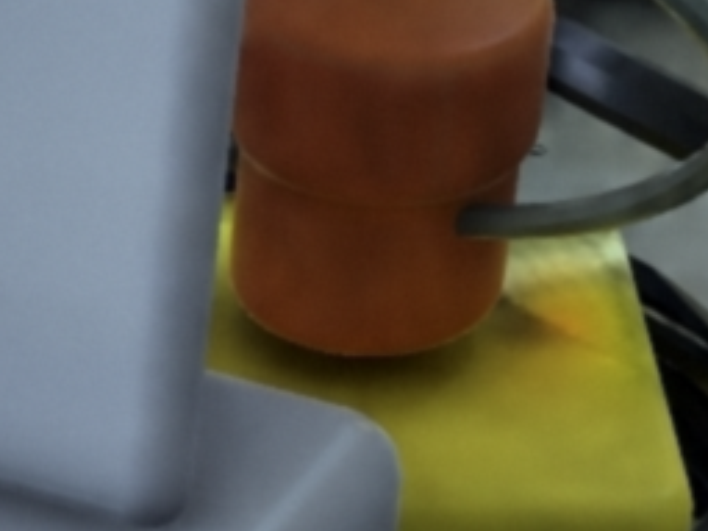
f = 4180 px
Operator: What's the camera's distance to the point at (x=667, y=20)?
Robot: 71.5 cm
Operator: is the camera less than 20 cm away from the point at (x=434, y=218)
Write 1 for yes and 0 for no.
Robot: 0
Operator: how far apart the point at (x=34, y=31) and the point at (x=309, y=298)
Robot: 16.2 cm
